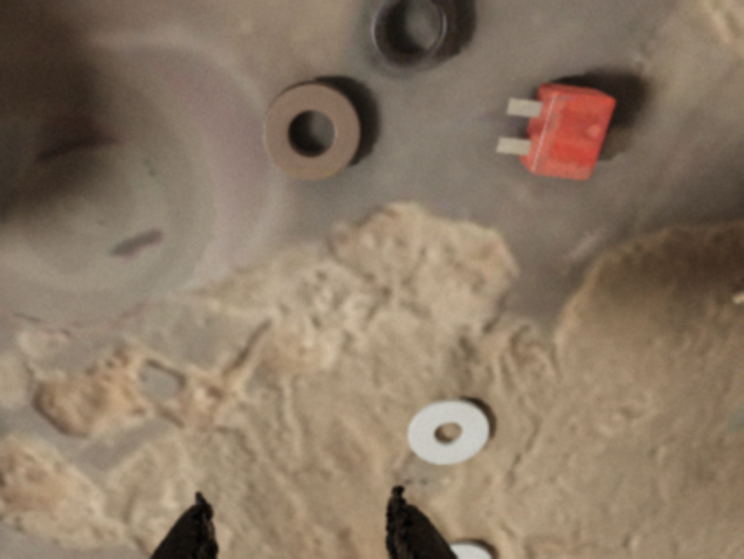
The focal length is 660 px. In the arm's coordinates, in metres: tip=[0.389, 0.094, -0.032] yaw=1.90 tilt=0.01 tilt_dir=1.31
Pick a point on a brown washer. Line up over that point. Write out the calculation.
Brown washer: pixel (341, 109)
Where the gripper would land: (299, 345)
Offset right in the image ≈ 0.011 m
Offset up in the image ≈ 0.071 m
Image right, in the arm's axes = (cos(yaw), sin(yaw)) = (cos(1.90), sin(1.90)) = (-0.323, 0.946)
Image up, in the arm's axes = (-sin(yaw), cos(yaw)) = (-0.946, -0.323)
Move = offset right · image right + offset up · image up = 0.011 · (-0.323, 0.946) + 0.071 · (-0.946, -0.323) = (-0.071, -0.013) m
Goal = tip + move = (0.389, 0.094) + (-0.071, -0.013) = (0.318, 0.081) m
Distance to move = √((-0.071)² + (-0.013)²) = 0.072 m
Lined up already (within 0.02 m)? 0.072 ≥ 0.02, so no
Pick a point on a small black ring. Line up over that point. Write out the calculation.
Small black ring: pixel (442, 44)
Where the gripper would land: (299, 345)
Offset right in the image ≈ 0.034 m
Offset up in the image ≈ 0.087 m
Image right, in the arm's axes = (cos(yaw), sin(yaw)) = (cos(1.90), sin(1.90)) = (-0.323, 0.946)
Image up, in the arm's axes = (-sin(yaw), cos(yaw)) = (-0.946, -0.323)
Move = offset right · image right + offset up · image up = 0.034 · (-0.323, 0.946) + 0.087 · (-0.946, -0.323) = (-0.093, 0.004) m
Goal = tip + move = (0.389, 0.094) + (-0.093, 0.004) = (0.296, 0.098) m
Distance to move = √((-0.093)² + 0.004²) = 0.093 m
Lined up already (within 0.02 m)? 0.093 ≥ 0.02, so no
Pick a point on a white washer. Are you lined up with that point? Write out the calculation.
White washer: pixel (430, 444)
Where the gripper would land: (299, 345)
Offset right in the image ≈ 0.043 m
Offset up in the image ≈ -0.036 m
Image right, in the arm's axes = (cos(yaw), sin(yaw)) = (cos(1.90), sin(1.90)) = (-0.323, 0.946)
Image up, in the arm's axes = (-sin(yaw), cos(yaw)) = (-0.946, -0.323)
Move = offset right · image right + offset up · image up = 0.043 · (-0.323, 0.946) + (-0.036) · (-0.946, -0.323) = (0.020, 0.052) m
Goal = tip + move = (0.389, 0.094) + (0.020, 0.052) = (0.409, 0.146) m
Distance to move = √(0.020² + 0.052²) = 0.056 m
Lined up (within 0.02 m)? 0.056 ≥ 0.02, so no
